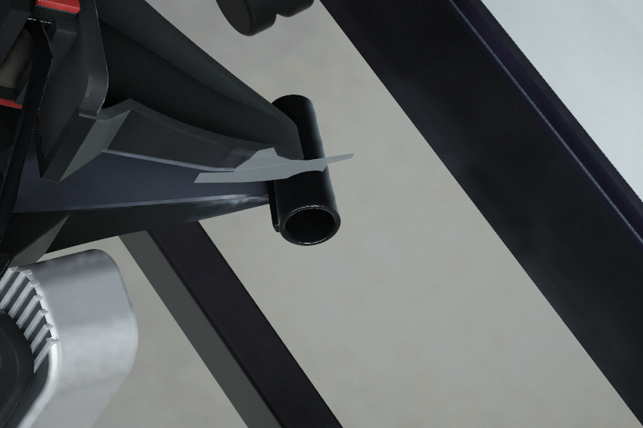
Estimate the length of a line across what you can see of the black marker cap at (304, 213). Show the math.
True size ≈ 1.7 cm
Endpoints: (295, 174), (312, 245)
Apparent size = sqrt((312 - 295)^2 + (245 - 174)^2) = 73 px
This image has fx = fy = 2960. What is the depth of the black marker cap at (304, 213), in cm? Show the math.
Depth = focal length * true size / apparent size = 2960 * 1.7 / 73 = 68.9 cm
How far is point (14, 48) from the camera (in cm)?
62.9
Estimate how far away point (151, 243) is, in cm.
120.6
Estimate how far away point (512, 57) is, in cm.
78.9
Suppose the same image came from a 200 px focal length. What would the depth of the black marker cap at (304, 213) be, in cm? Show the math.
Depth = focal length * true size / apparent size = 200 * 1.7 / 73 = 4.7 cm
